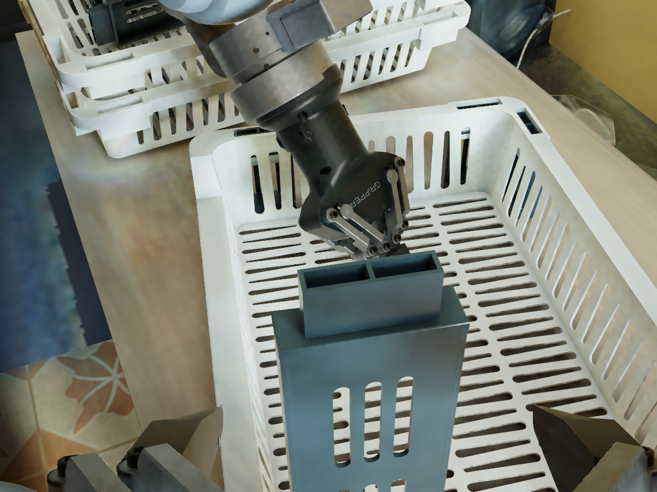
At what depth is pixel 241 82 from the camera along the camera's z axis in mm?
533

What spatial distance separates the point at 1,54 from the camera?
1.11m

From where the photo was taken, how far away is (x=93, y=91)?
65.8cm

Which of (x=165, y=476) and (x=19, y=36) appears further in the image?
(x=19, y=36)

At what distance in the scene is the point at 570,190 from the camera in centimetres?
57.6

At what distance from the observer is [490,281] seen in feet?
2.07

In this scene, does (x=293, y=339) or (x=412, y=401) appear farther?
(x=412, y=401)

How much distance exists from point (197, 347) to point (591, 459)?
45.0 centimetres

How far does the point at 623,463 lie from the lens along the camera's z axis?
13.8 cm

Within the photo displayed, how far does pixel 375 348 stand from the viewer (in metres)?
0.22

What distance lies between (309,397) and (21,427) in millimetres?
1334

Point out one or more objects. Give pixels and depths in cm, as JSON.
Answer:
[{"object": "dark slotted post", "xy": [347, 335], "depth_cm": 21.4}, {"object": "white basket", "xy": [492, 137], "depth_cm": 67.7}]

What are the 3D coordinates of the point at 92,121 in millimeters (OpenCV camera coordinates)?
(-206, -109, 674)

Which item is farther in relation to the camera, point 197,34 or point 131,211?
point 131,211

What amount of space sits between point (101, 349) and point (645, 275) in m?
1.24

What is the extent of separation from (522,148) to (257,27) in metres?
0.26

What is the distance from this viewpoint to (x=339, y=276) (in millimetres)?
211

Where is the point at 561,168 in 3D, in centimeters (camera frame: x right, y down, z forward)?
(18.1, -6.0, 59.7)
